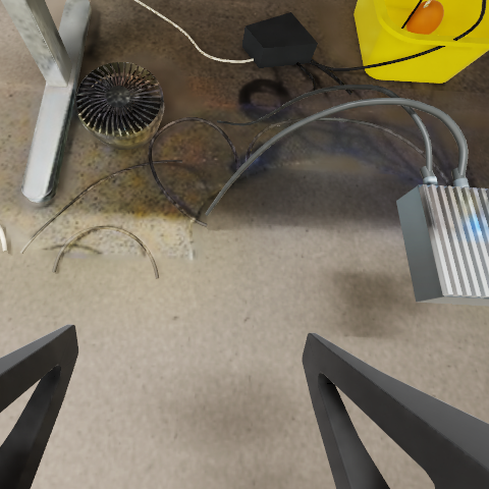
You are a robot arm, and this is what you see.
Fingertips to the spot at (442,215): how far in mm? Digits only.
317

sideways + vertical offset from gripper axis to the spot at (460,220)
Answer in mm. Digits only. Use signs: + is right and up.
+269, -15

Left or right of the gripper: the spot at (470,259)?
right

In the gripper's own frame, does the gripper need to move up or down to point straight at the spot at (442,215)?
down

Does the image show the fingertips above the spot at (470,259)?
no

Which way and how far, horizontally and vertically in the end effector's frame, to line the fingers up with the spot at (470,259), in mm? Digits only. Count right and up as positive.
+266, -45

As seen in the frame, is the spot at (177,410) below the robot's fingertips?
yes

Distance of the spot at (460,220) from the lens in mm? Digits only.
299

